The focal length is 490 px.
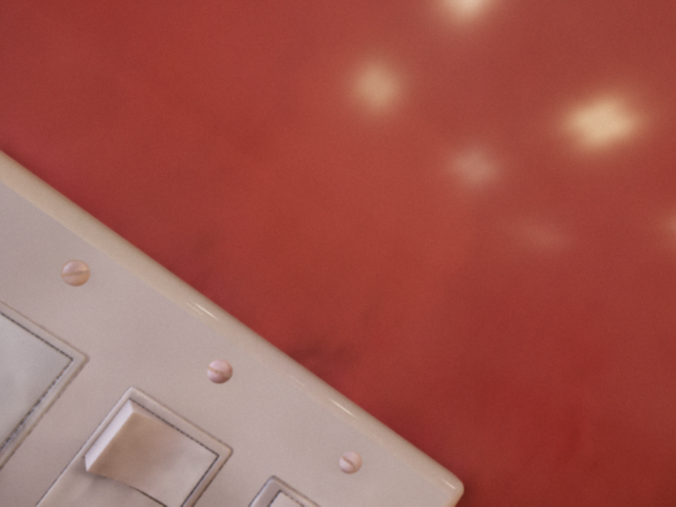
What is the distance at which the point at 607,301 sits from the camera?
0.170 meters

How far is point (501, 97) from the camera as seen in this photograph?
0.161 m

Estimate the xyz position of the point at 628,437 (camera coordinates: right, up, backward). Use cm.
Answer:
(10.5, -6.7, -17.2)

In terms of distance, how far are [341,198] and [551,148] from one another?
0.249 ft

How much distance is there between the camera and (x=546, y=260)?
0.165 metres

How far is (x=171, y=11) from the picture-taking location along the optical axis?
0.141 m

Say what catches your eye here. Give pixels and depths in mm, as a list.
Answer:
- switch plate (14, 216): 126 mm
- light switch (78, 485): 129 mm

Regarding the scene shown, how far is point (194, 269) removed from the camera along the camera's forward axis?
0.470 feet

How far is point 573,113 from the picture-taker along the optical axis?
167 mm

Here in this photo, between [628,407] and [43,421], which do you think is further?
[628,407]

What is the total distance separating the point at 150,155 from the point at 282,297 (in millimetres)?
55

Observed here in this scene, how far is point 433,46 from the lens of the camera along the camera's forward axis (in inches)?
6.17

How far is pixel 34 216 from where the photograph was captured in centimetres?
12.7

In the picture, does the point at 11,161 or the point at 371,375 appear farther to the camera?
the point at 371,375

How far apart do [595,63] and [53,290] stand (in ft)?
0.606

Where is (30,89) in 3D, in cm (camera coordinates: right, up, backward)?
(-8.2, 4.4, -13.5)

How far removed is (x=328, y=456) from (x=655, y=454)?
124 millimetres
